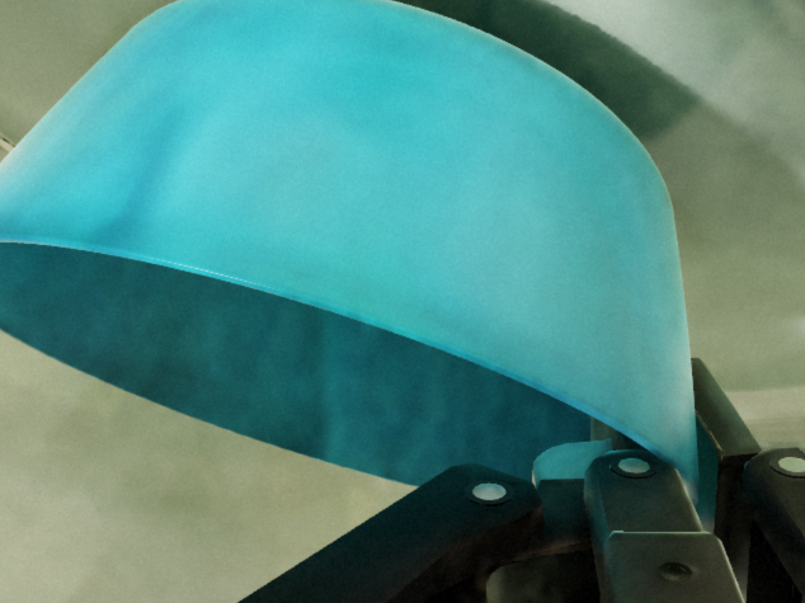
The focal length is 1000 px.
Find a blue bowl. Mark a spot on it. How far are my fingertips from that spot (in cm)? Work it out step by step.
Where the fingertips would meet: at (644, 415), depth ≈ 17.0 cm
Blue bowl: at (249, 136), depth ≈ 11.3 cm
Ahead = object depth - fingertip depth = 11.3 - 17.0 = -5.7 cm
Right of the fingertips ≈ -5.6 cm
Down from the fingertips ≈ -4.2 cm
Distance = √(ahead² + right² + down²) = √((-5.7)² + (-5.6)² + (-4.2)²) = 9.0 cm
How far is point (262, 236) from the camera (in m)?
0.10
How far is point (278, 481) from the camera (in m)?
0.31
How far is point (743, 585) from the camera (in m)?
0.13
